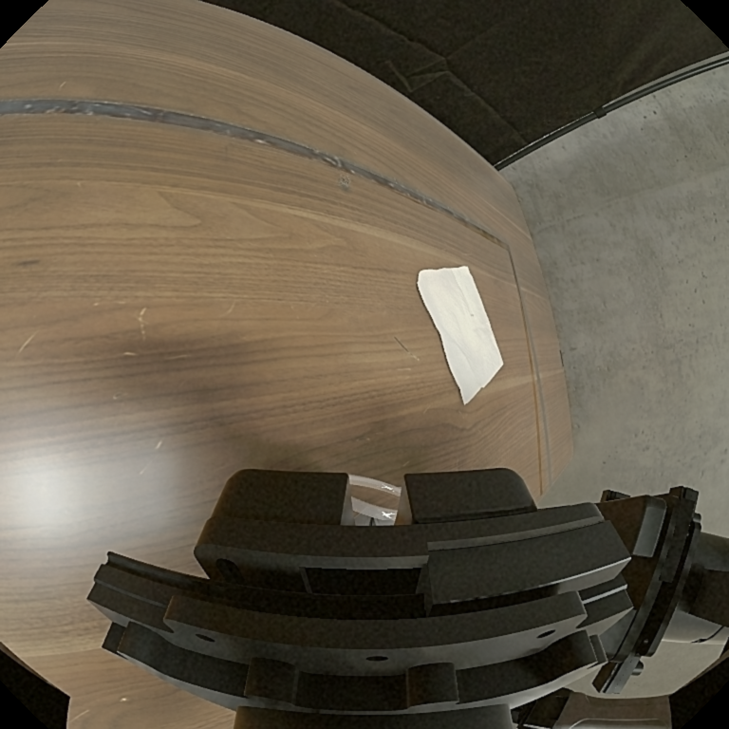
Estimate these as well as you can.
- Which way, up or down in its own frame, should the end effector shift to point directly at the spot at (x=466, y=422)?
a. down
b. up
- a.
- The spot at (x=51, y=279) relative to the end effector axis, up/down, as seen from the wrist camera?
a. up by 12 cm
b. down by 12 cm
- a.
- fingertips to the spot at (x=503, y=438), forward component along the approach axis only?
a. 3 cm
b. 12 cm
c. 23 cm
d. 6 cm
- c.
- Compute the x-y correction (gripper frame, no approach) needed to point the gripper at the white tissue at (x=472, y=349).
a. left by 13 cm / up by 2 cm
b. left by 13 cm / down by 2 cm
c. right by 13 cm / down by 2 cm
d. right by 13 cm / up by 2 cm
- c.
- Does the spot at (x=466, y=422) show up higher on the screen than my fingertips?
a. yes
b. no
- a.
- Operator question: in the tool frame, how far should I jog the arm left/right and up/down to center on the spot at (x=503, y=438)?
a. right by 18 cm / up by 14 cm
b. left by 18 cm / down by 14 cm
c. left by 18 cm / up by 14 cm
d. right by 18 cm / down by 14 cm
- d.
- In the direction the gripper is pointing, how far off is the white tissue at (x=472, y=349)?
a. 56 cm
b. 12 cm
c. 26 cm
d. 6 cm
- c.
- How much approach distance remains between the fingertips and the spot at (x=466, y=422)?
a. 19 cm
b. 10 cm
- a.
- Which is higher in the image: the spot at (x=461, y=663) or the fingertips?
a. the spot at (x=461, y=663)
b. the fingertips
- b.
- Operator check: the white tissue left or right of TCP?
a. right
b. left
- a.
